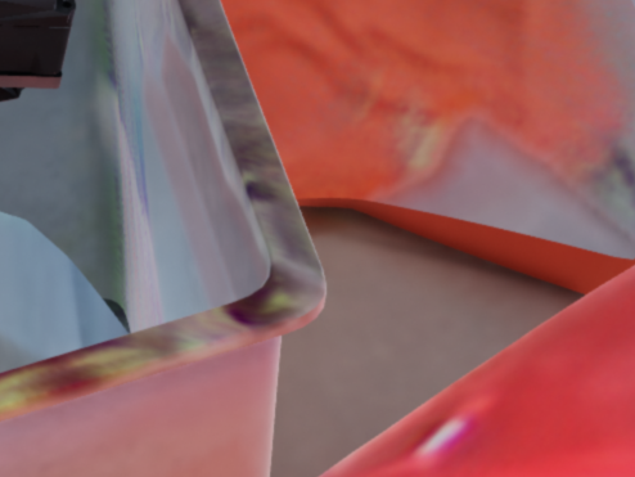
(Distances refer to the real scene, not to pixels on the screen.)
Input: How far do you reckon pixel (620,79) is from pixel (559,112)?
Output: 23 mm.
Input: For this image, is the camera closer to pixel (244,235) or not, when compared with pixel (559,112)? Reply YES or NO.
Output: YES.
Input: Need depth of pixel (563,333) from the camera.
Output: 533 mm.
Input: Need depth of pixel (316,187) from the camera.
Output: 857 mm.
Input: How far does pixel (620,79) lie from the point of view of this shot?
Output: 841 mm.
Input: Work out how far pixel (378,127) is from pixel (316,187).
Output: 29 mm.
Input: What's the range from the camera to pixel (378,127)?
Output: 856 mm.
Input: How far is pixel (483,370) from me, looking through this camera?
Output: 532 mm.
